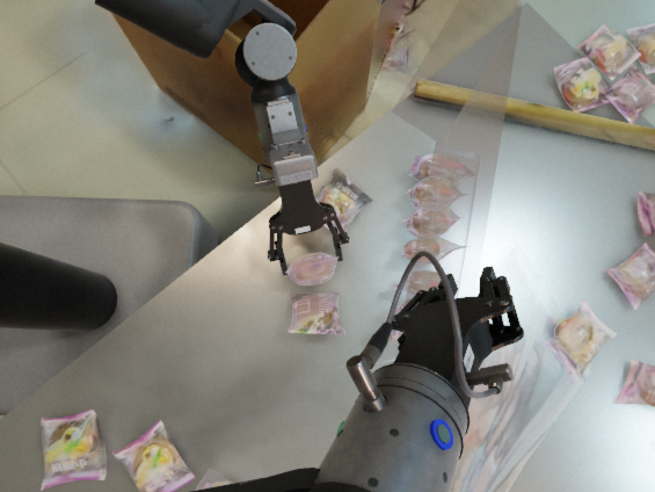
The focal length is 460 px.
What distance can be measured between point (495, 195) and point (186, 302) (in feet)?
1.633

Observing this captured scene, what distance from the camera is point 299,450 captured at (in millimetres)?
629

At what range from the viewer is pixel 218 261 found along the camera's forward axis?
2.232 ft

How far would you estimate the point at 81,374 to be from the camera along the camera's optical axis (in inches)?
25.35

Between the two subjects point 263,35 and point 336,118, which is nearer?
point 263,35

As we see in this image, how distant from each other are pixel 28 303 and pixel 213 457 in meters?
0.376

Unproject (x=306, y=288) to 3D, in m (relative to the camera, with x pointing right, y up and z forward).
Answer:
(-0.031, -0.063, 0.675)

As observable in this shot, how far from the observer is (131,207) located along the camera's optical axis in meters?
1.054

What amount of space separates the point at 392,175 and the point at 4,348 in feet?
2.924

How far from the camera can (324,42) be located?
33.14 inches

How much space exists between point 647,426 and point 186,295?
0.696 meters

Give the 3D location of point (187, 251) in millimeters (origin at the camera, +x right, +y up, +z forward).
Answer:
(-314, -12, 1036)

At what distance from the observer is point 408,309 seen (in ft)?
1.118

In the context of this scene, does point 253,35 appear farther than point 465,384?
Yes

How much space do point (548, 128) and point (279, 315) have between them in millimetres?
526

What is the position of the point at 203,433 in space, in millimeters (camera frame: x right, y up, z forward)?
(-170, -258, 631)

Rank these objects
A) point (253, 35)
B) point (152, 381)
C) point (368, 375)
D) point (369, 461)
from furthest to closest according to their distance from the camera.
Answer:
point (152, 381)
point (253, 35)
point (368, 375)
point (369, 461)

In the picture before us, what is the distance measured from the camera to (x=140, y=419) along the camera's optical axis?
0.633 metres

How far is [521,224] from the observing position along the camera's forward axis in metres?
0.702

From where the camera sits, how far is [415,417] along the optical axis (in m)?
0.203

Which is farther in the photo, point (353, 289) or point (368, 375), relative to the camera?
point (353, 289)

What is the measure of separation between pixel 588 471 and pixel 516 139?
1.656 ft

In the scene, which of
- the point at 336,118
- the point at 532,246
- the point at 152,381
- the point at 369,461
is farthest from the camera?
the point at 336,118
